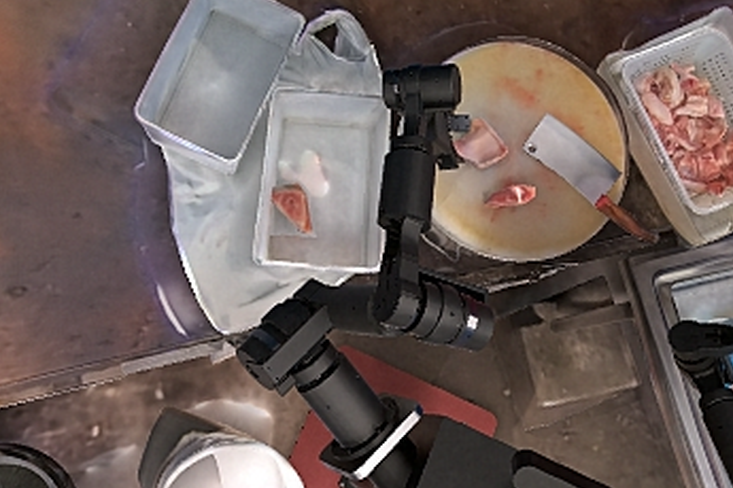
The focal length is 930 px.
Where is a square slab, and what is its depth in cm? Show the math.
Pixel: (547, 393)
Edges: (506, 374), (624, 332)
Apparent span = √((624 - 506)² + (374 - 332)²) = 125 px
Real span ≈ 33.1 cm
Depth = focal length × real span / apparent span = 930 × 33.1 / 125 = 246.3 cm
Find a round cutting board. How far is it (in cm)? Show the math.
Pixel: (561, 211)
Edges: (525, 260), (540, 47)
Apparent span = √((540 - 525)² + (260 - 47)²) = 214 px
Real span ≈ 41.2 cm
Depth = focal length × real span / apparent span = 930 × 41.2 / 214 = 179.0 cm
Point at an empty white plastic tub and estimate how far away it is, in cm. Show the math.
Pixel: (226, 85)
Edges: (163, 47), (269, 97)
Apparent span = √((269 - 163)² + (97 - 47)²) = 117 px
Real span ≈ 21.0 cm
Depth = focal length × real span / apparent span = 930 × 21.0 / 117 = 166.9 cm
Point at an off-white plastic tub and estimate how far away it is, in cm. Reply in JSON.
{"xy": [668, 196], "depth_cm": 176.6}
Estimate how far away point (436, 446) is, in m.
1.406
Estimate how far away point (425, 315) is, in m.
1.157
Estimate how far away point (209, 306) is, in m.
1.629
